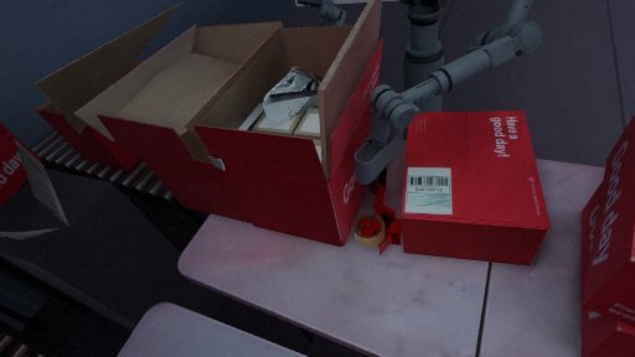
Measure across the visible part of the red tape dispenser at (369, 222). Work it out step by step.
Actual span: about 13.2 cm
Edges: (353, 229), (395, 212)
Span in the image = sqrt((395 - 353)^2 + (229 - 212)^2) = 45 px
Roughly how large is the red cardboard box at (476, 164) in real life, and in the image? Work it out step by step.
Actual span: about 43.2 cm
Edges: (476, 111), (476, 260)
Span in the image = 260 - 111 = 149 px
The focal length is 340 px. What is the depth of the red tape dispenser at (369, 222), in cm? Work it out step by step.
Depth = focal length * actual span / span in the image = 340 * 13.2 / 45 = 99.7 cm
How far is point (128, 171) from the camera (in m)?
1.544
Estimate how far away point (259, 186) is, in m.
0.922
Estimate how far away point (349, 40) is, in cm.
67.0
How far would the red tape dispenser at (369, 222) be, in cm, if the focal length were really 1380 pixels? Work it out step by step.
Depth = focal length * actual span / span in the image = 1380 * 13.2 / 45 = 404.8 cm
